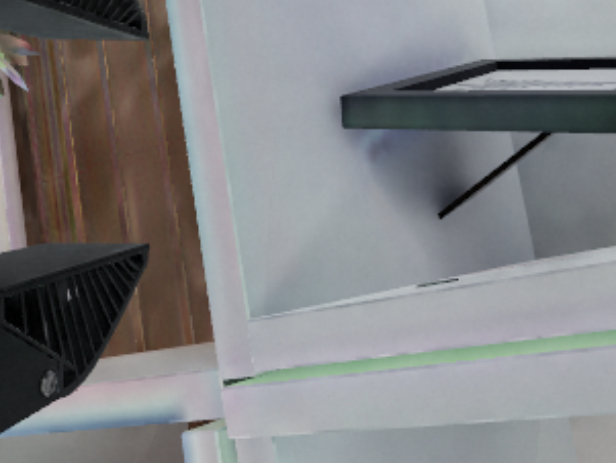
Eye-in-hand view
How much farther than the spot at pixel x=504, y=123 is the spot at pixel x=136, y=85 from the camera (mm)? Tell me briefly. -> That's about 453mm.
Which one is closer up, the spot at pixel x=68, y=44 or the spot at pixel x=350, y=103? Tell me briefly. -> The spot at pixel x=350, y=103, by the look of it.
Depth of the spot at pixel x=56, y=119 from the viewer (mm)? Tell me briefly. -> Somewhere near 790mm.
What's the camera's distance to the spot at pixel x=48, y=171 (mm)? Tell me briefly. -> 799mm or so.
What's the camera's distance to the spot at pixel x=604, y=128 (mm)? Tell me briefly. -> 253mm, roughly.
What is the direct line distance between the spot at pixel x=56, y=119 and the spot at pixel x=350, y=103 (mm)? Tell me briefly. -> Roughly 554mm.
